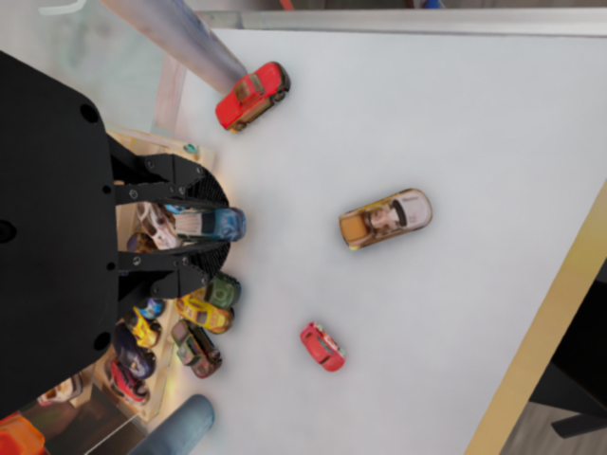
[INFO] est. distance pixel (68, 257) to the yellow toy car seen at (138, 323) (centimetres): 23.1
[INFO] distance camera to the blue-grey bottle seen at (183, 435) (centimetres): 20.2
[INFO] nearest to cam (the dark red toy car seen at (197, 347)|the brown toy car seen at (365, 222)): brown toy car
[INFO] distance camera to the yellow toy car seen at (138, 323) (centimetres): 23.3
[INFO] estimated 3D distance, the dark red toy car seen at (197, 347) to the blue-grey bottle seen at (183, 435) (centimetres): 7.5
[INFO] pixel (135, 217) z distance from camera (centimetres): 25.0
